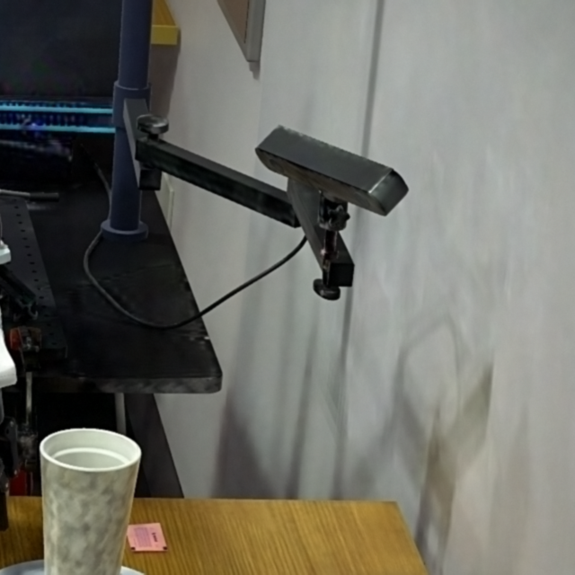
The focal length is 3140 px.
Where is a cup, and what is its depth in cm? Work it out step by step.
Location: (97, 469)
Edge pixels: (42, 501), (132, 501)
Span in pixels = 132 - 42 = 90 px
Actual span ≈ 8.0 cm
Depth = focal length · actual span / span in pixels = 3140 · 8.0 / 90 = 279.1 cm
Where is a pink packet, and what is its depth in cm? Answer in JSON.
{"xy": [148, 539], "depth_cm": 296.2}
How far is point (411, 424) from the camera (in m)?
3.14
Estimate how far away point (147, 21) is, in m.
3.36
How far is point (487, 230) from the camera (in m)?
2.86
